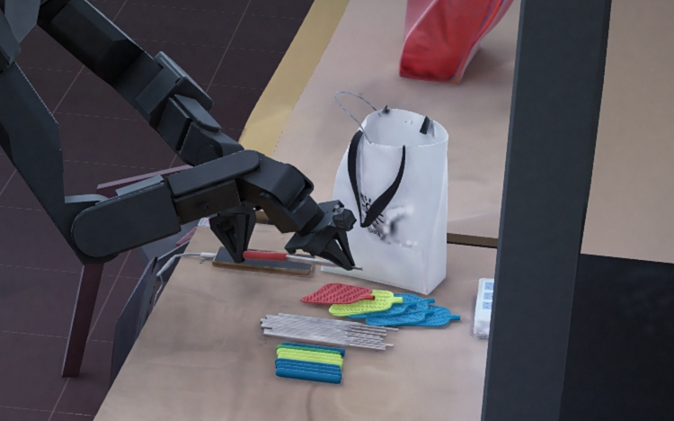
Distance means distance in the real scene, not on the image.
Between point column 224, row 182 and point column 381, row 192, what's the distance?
About 0.37 metres.
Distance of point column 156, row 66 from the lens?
Roughly 4.68 metres from the viewpoint.
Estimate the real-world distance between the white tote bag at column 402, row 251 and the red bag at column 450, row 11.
1.25 metres
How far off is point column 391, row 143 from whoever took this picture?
It's roughly 4.63 metres from the lens.
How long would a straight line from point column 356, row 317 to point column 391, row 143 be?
0.39 metres
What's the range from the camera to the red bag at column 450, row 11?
Looks like 5.63 metres.
